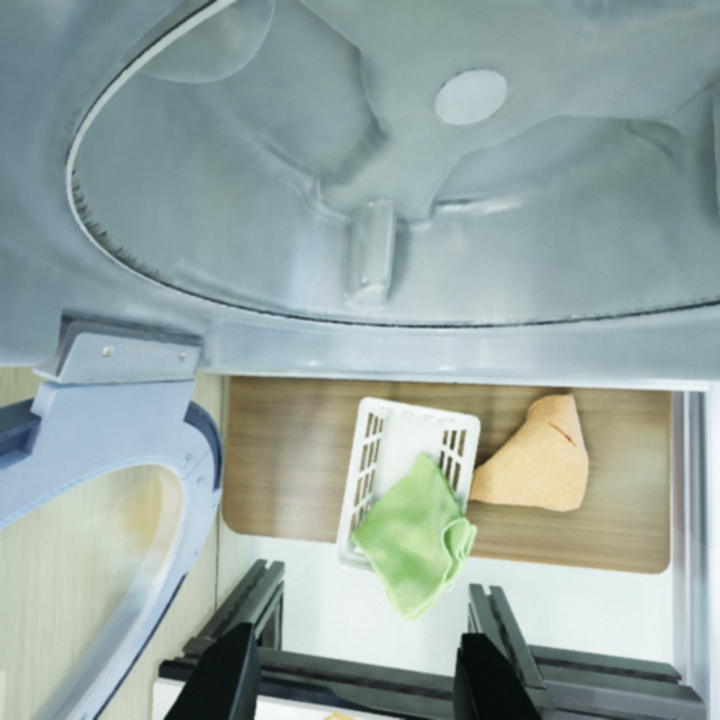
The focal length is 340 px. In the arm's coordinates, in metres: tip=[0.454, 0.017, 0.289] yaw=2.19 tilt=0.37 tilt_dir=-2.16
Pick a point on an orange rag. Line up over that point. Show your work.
Orange rag: pixel (524, 475)
Where the gripper would land: (392, 443)
Offset right in the picture ≈ 0.117 m
Offset up in the picture ≈ -0.018 m
Picture right, in the arm's axes = (cos(yaw), sin(yaw)) = (cos(2.19), sin(2.19)) = (-0.580, 0.814)
Picture up, in the arm's axes = (-sin(yaw), cos(yaw)) = (-0.814, -0.580)
Move = offset right * picture right + offset up * picture up = 0.117 * (-0.580, 0.814) + (-0.018) * (-0.814, -0.580) = (-0.053, 0.106) m
Goal = tip + move = (0.454, 0.017) + (-0.053, 0.106) = (0.401, 0.123) m
Distance to move = sqrt((-0.053)^2 + 0.106^2) = 0.119 m
Lined up to begin with (within 0.02 m)? 0.119 >= 0.02, so no
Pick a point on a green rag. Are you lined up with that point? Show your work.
Green rag: pixel (419, 519)
Where the gripper would land: (392, 443)
Offset right in the picture ≈ 0.024 m
Offset up in the picture ≈ -0.056 m
Picture right, in the arm's axes = (cos(yaw), sin(yaw)) = (cos(2.19), sin(2.19)) = (-0.580, 0.814)
Picture up, in the arm's axes = (-sin(yaw), cos(yaw)) = (-0.814, -0.580)
Move = offset right * picture right + offset up * picture up = 0.024 * (-0.580, 0.814) + (-0.056) * (-0.814, -0.580) = (0.032, 0.052) m
Goal = tip + move = (0.454, 0.017) + (0.032, 0.052) = (0.486, 0.069) m
Distance to move = sqrt(0.032^2 + 0.052^2) = 0.061 m
Lined up (within 0.02 m)? 0.061 >= 0.02, so no
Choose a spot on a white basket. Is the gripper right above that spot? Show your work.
White basket: pixel (411, 432)
Where the gripper would land: (392, 443)
Offset right in the picture ≈ 0.018 m
Offset up in the picture ≈ 0.012 m
Picture right, in the arm's axes = (cos(yaw), sin(yaw)) = (cos(2.19), sin(2.19)) = (-0.580, 0.814)
Picture up, in the arm's axes = (-sin(yaw), cos(yaw)) = (-0.814, -0.580)
Move = offset right * picture right + offset up * picture up = 0.018 * (-0.580, 0.814) + 0.012 * (-0.814, -0.580) = (-0.020, 0.008) m
Goal = tip + move = (0.454, 0.017) + (-0.020, 0.008) = (0.434, 0.025) m
Distance to move = sqrt((-0.020)^2 + 0.008^2) = 0.022 m
Lined up (within 0.02 m)? 0.022 >= 0.02, so no
